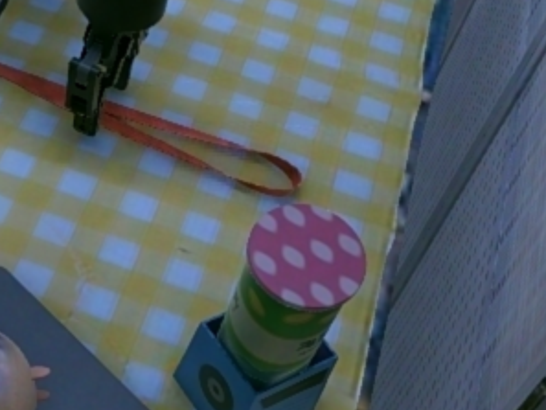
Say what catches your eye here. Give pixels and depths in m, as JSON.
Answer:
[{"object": "green can", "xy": [282, 348], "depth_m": 0.671}, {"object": "red lanyard", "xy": [133, 113], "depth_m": 0.968}]

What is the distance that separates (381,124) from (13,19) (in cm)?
36.9

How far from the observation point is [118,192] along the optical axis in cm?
90.5

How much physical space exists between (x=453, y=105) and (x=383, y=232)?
0.69 meters

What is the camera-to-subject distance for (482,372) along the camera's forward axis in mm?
927

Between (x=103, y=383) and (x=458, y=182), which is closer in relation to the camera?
(x=103, y=383)

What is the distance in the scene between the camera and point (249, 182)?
93.4 cm

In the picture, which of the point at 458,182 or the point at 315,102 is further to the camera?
the point at 458,182

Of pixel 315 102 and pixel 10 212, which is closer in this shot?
pixel 10 212

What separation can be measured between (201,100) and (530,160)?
1.029 feet

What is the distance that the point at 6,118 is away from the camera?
0.93m

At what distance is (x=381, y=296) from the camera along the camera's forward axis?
0.90 meters

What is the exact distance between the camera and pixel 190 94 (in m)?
1.00

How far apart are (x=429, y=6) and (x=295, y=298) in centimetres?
64.2

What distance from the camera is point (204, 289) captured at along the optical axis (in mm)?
862

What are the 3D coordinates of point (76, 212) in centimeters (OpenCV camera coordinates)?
(-16.4, 0.6, 88.0)

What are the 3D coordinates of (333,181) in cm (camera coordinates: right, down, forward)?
(5.4, -2.2, 97.6)

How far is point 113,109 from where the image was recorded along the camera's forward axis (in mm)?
965
